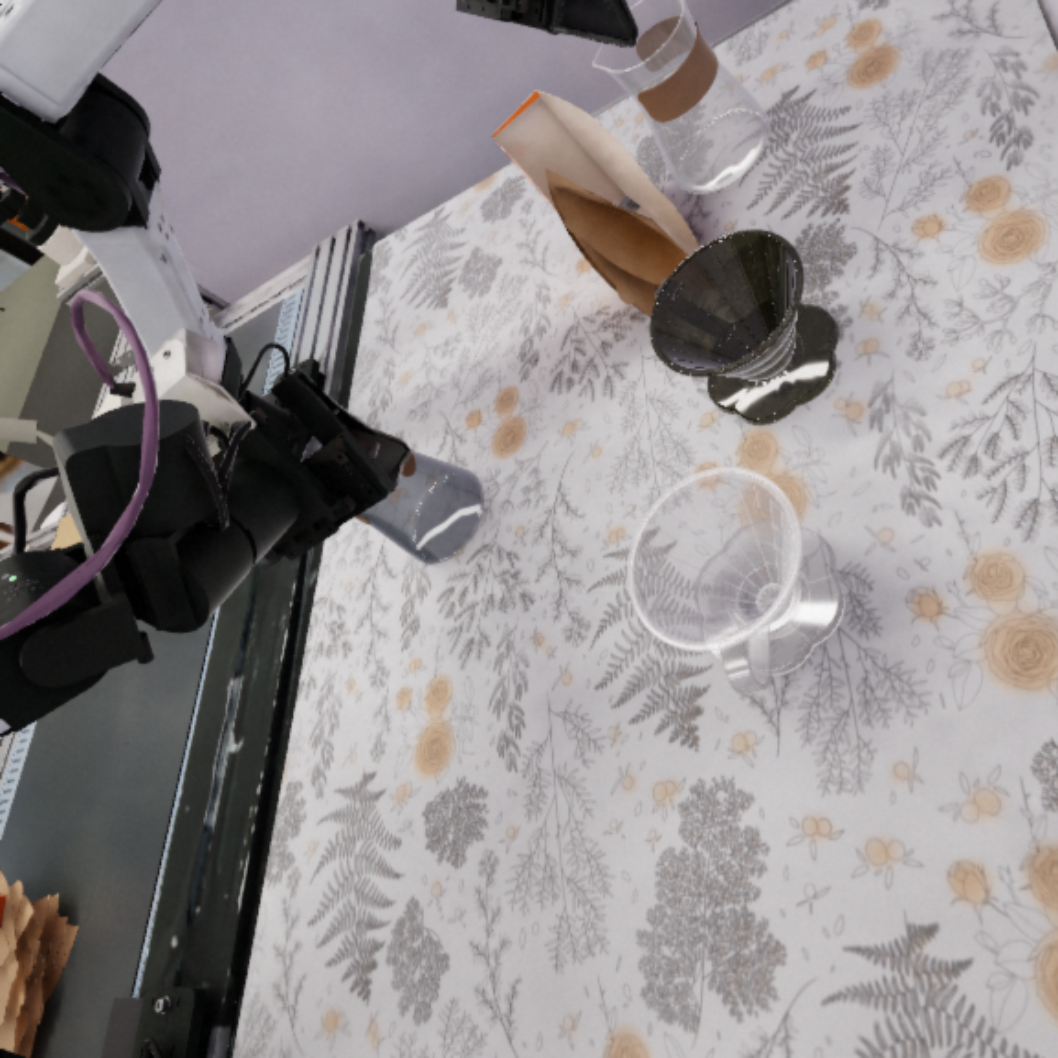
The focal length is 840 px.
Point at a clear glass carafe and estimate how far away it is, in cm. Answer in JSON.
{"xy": [699, 140], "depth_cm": 65.7}
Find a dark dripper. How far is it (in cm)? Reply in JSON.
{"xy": [743, 318], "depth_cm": 58.1}
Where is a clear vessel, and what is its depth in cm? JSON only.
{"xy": [741, 547], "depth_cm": 51.1}
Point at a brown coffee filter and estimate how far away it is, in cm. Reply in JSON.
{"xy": [650, 250], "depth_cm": 68.0}
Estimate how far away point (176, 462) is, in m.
0.43
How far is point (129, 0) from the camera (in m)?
0.50
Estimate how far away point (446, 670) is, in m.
0.66
